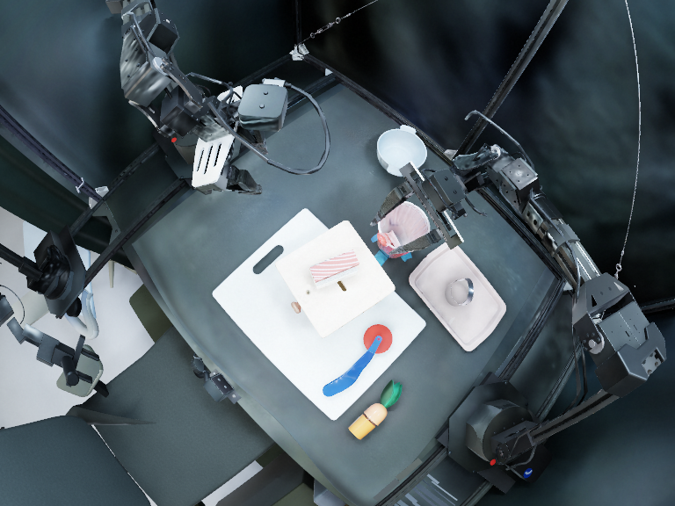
* **measured depth of the spot at pixel [118, 216]:** 24.3 in
* **closer to camera (the bowl located at [390, 155] vs the toy salmon slice located at [330, 264]):** The toy salmon slice
* **the blue handled utensil located at [376, 343] depth value:** 21.5 in
* **the metal cutter located at [469, 285] distance from viewpoint:** 21.1 in
* **sensor-to-shallow pink tray located at [479, 313] distance:** 23.4 in
* **the spot at pixel [35, 271] / the wooden drawer box located at [362, 288] distance:** 28.2 in
* **camera range to the spot at pixel [373, 287]:** 19.1 in
* **the wooden drawer box located at [362, 288] distance from lens:** 19.1 in
